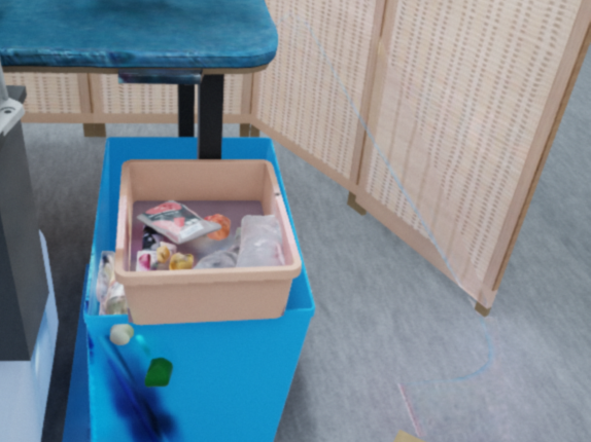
depth reading for the peach storage crate at <259, 295> ... 39.5 inches
width of the peach storage crate at <259, 295> in scene ... 10.4 inches
